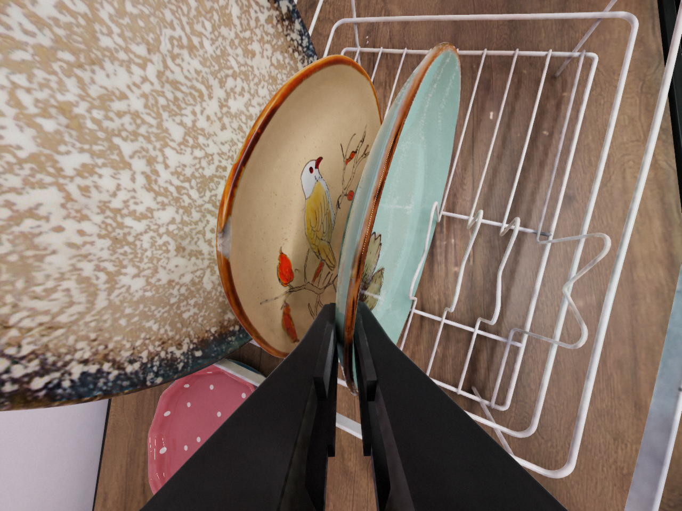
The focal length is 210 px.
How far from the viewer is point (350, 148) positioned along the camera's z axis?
0.553 feet

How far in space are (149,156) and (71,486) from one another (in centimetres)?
55.5

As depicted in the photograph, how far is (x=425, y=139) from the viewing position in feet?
0.471

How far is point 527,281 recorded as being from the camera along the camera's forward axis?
0.220m

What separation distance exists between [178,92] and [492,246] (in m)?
0.296

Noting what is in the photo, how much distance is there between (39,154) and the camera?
8.2cm

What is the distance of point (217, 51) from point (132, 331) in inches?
6.90

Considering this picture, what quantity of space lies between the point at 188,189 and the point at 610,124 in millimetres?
329

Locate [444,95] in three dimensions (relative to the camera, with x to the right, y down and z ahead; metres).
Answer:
(0.061, -0.095, 0.122)

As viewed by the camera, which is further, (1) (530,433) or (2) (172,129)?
(1) (530,433)

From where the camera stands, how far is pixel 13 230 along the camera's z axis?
81 mm

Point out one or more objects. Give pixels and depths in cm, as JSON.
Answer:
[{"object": "white wire dish rack", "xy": [585, 15], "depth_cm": 18.7}]

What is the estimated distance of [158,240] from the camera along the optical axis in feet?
0.402

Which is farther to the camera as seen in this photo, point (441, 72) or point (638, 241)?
point (638, 241)

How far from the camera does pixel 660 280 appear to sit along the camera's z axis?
0.196 metres

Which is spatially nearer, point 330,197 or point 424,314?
point 330,197

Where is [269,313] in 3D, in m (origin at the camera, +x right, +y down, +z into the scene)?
(-0.042, 0.034, 0.122)

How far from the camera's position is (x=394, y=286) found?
7.43 inches
